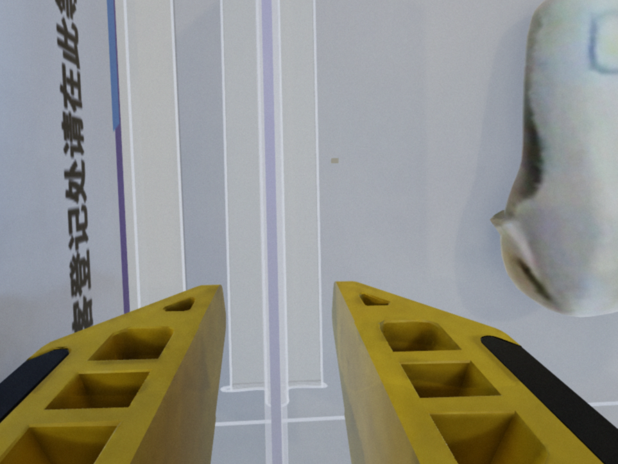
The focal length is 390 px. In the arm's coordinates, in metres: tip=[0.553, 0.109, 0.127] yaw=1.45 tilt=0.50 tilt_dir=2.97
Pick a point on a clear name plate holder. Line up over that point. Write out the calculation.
Clear name plate holder: pixel (292, 356)
Going straight down, the gripper lands at: (275, 248)
Gap right in the image ≈ 0.006 m
Gap up in the image ≈ -0.053 m
Image right, in the arm's axes = (cos(yaw), sin(yaw)) = (cos(1.45), sin(1.45)) = (0.121, 0.993)
Image up, in the arm's axes = (-sin(yaw), cos(yaw)) = (-0.993, 0.121)
Move = gap right · image right + gap up · image up = 0.006 · (0.121, 0.993) + (-0.053) · (-0.993, 0.121) = (0.053, 0.000) m
Target = tip + move = (0.553, 0.109) + (0.053, 0.000) = (0.606, 0.109) m
Distance to move = √(0.053² + 0.000²) = 0.053 m
Lined up before moving (within 0.02 m)? 0.053 ≥ 0.02, so no
